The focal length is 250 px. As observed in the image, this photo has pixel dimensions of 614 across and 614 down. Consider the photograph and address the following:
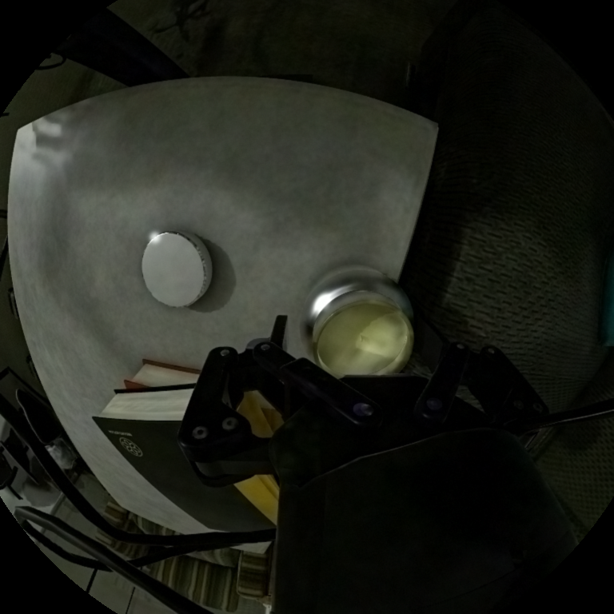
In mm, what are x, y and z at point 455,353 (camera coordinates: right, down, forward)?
(74, 23, 107)

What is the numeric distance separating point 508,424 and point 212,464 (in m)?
0.10

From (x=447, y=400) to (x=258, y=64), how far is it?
0.78 metres

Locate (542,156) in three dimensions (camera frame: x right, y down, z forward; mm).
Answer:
(252, -161, 143)

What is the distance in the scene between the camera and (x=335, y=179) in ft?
0.53

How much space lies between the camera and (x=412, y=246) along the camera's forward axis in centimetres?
33.5

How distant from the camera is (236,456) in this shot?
66mm

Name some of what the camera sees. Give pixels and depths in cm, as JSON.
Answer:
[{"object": "round silver container", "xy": [181, 257], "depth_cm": 17.1}]

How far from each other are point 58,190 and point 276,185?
25.9cm

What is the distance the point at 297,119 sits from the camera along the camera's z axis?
144 millimetres

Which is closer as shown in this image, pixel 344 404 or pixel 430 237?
pixel 344 404

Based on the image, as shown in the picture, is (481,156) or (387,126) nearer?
(387,126)

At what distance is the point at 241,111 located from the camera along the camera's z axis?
141mm

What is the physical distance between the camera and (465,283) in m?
0.23

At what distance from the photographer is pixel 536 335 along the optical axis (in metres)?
0.22

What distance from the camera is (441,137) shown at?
26.2 centimetres

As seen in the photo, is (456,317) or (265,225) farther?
(456,317)

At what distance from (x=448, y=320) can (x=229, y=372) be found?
0.24 m
